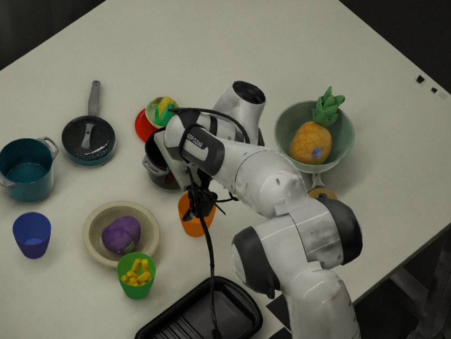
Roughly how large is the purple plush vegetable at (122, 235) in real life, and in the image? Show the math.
Physical size ≈ 8.4 cm
Edge pixels: (106, 248), (139, 223)
Size in pixels = √((139 - 106)² + (248 - 223)²) = 41 px
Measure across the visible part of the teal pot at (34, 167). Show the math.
Physical size ≈ 13.2 cm
Edge pixels: (18, 201), (29, 138)
Size in pixels = √((29 - 18)² + (201 - 138)²) = 64 px
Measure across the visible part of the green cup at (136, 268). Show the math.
Physical size ≈ 9.7 cm
Edge pixels: (136, 252), (136, 299)
Size in pixels = 299 - 252 = 47 px
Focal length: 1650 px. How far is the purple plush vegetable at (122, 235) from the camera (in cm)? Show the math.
Depth = focal length × physical size / size in pixels = 1650 × 8.4 / 41 = 338.0 cm
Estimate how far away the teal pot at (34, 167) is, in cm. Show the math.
Depth = focal length × physical size / size in pixels = 1650 × 13.2 / 64 = 340.3 cm
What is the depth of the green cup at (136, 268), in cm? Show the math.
Depth = focal length × physical size / size in pixels = 1650 × 9.7 / 47 = 340.5 cm
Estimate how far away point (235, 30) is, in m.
3.68
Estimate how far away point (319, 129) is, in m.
3.43
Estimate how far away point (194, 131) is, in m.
2.93
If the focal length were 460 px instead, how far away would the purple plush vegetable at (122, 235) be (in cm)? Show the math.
Depth = focal length × physical size / size in pixels = 460 × 8.4 / 41 = 94.2 cm
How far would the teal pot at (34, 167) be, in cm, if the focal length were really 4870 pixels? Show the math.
Depth = focal length × physical size / size in pixels = 4870 × 13.2 / 64 = 1004.4 cm
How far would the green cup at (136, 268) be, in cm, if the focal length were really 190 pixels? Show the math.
Depth = focal length × physical size / size in pixels = 190 × 9.7 / 47 = 39.2 cm
